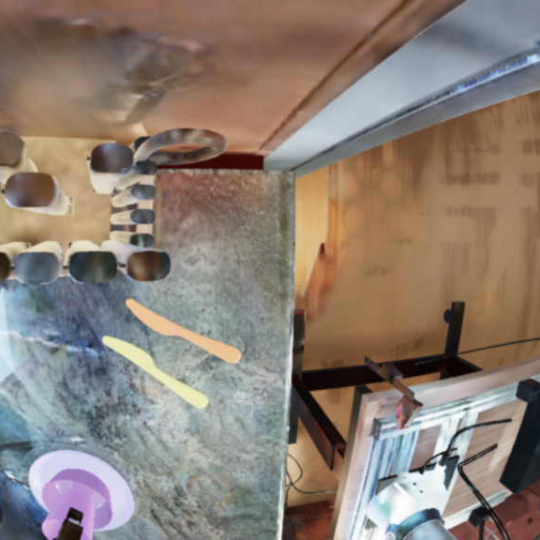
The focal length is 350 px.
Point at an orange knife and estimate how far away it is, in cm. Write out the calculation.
Position in the image: (164, 323)
Opposite edges: (128, 307), (238, 360)
Size in the image = √((238 − 128)² + (360 − 307)²) = 122 px
Actual size ≈ 16.6 cm
Depth = focal length × actual size ÷ size in the image = 350 × 16.6 ÷ 122 = 47.6 cm
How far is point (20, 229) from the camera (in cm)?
20.9
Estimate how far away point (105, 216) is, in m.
0.246
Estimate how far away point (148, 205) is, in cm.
38.0
